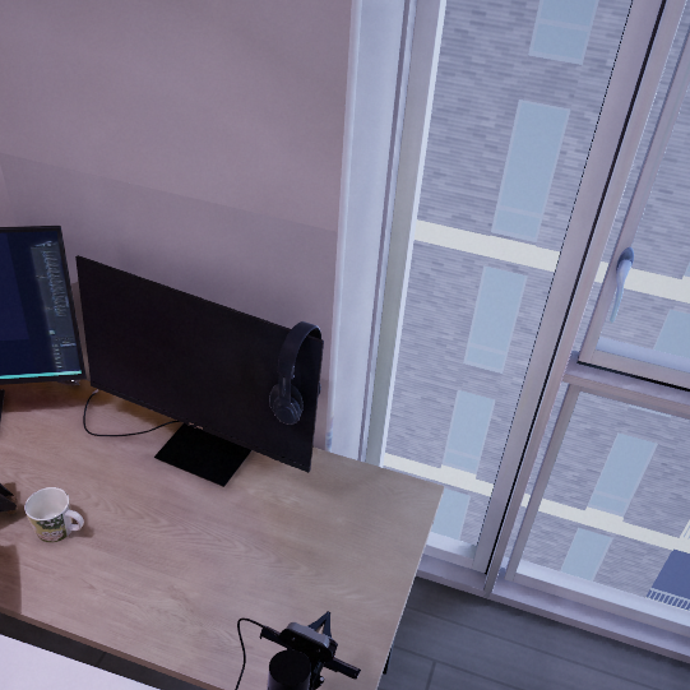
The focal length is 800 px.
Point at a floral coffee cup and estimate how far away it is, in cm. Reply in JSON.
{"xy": [58, 517], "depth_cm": 152.6}
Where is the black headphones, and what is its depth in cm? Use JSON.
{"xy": [291, 411], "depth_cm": 147.4}
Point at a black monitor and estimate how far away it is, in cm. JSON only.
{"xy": [166, 352], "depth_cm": 158.8}
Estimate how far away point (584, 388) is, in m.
1.858
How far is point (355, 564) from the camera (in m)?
1.575
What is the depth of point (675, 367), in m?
1.750
